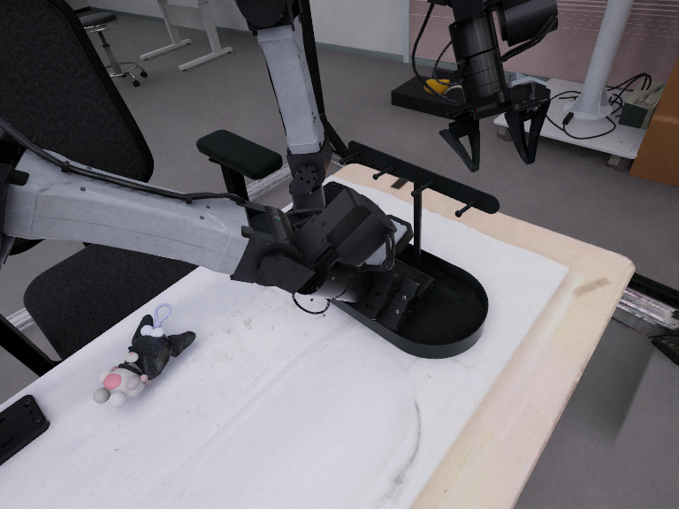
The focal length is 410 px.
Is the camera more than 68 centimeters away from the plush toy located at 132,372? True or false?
false
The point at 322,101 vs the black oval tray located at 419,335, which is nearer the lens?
the black oval tray located at 419,335
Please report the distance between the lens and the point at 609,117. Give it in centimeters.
~201.1 centimeters
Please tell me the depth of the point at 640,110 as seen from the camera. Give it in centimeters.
~187.1 centimeters
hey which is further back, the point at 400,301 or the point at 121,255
the point at 121,255
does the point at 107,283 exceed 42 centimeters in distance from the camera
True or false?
true
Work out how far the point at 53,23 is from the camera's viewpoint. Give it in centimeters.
~96.4 centimeters
